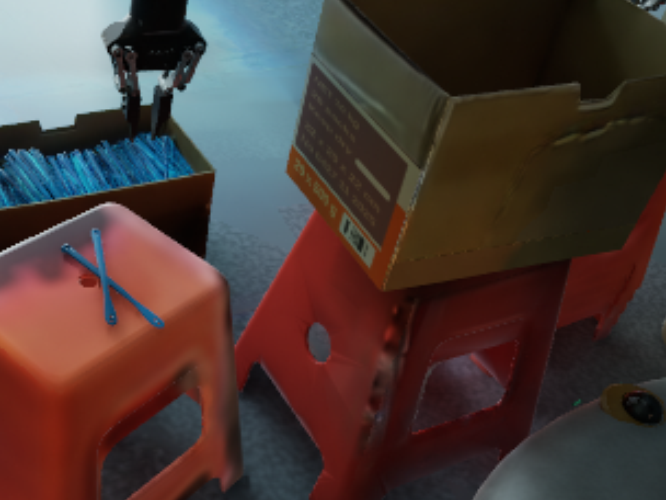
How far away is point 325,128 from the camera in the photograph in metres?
0.844

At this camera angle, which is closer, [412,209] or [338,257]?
[412,209]

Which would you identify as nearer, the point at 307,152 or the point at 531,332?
the point at 307,152

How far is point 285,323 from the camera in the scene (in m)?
1.025

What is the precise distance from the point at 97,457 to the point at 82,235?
224 mm

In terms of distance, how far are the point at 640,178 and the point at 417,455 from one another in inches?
15.53

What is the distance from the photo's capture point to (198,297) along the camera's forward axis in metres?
0.795

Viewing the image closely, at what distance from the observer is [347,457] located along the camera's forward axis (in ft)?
3.124

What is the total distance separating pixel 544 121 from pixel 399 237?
0.162 metres

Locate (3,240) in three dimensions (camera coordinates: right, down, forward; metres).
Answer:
(-0.441, -0.013, 1.074)

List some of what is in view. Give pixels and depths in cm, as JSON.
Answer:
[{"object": "brown carton", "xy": [524, 121], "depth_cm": 74.6}, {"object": "red plastic stool", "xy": [380, 437], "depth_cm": 93.3}, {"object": "orange stool", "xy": [55, 398], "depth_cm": 67.2}]

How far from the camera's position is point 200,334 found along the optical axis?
0.813 m

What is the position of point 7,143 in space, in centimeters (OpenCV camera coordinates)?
(-48.6, -15.9, 120.1)

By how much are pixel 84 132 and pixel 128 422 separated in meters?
0.639

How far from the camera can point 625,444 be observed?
83.9 centimetres

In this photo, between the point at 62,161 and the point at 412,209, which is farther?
the point at 62,161

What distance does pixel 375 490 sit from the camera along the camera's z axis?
0.982 m

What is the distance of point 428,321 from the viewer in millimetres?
877
